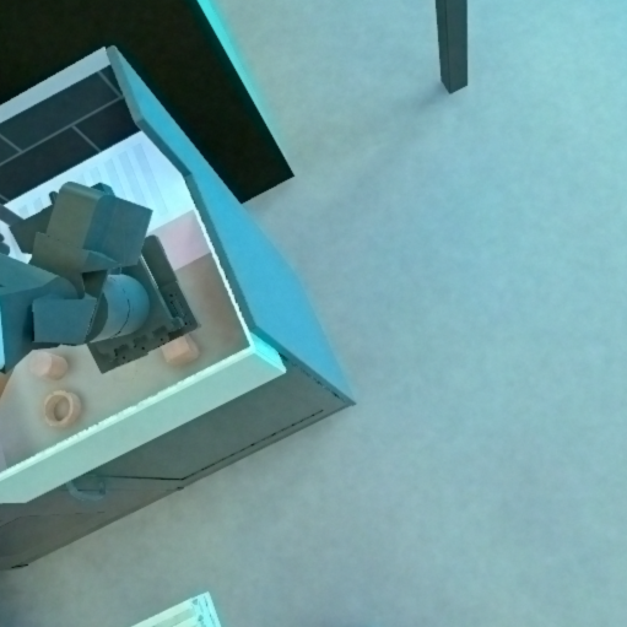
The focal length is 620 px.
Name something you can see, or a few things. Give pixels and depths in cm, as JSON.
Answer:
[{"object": "short cylinder", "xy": [52, 367], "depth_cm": 70.8}, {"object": "wooden ring", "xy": [46, 412], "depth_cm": 70.9}]

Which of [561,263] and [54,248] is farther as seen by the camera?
[561,263]

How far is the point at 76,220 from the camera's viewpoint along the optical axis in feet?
1.52

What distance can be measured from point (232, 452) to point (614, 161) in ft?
2.77

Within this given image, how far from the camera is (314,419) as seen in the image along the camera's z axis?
1044mm

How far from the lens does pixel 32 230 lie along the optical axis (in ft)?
1.83

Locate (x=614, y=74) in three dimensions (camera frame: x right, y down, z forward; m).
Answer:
(0.560, -0.445, 1.146)

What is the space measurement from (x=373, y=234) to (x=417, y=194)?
0.373 feet

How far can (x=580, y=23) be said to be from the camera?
3.907 feet

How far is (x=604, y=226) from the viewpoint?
1073 mm

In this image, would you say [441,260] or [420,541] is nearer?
[420,541]

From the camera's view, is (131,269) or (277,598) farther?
(277,598)

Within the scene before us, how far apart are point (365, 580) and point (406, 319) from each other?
0.45 meters

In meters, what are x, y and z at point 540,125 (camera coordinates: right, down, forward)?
(0.424, -0.350, 1.153)

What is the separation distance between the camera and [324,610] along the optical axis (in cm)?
101.0

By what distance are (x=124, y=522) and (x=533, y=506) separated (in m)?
0.72

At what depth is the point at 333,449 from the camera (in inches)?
42.53

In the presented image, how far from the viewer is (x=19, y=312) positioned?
409 millimetres
